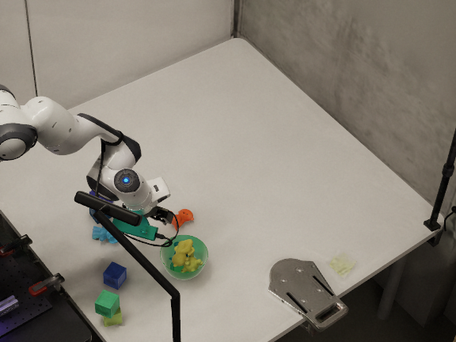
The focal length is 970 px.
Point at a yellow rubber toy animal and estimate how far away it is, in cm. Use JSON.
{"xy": [183, 247], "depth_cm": 306.2}
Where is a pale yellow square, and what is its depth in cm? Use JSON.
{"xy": [344, 264], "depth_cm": 320.5}
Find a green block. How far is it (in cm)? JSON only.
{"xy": [108, 308], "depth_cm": 286.0}
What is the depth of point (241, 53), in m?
3.872
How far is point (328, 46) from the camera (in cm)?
351.0
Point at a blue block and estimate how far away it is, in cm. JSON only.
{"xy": [114, 277], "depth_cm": 300.0}
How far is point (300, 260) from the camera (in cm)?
317.2
